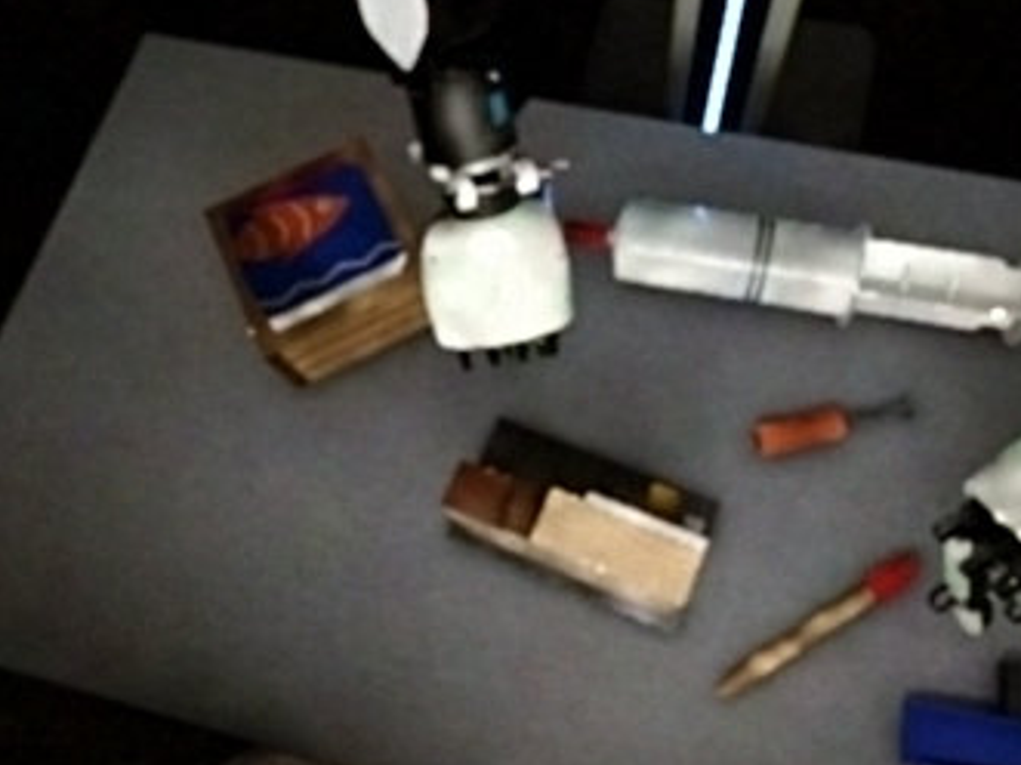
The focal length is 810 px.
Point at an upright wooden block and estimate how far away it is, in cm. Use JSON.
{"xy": [544, 504], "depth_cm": 50.3}
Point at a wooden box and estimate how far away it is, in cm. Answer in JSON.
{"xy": [279, 239], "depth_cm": 66.2}
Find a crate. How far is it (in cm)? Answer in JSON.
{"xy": [328, 340], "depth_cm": 66.2}
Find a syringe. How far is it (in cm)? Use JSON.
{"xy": [865, 263], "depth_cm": 65.5}
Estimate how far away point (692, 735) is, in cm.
60.2
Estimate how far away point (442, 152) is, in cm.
45.1
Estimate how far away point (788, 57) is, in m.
1.407
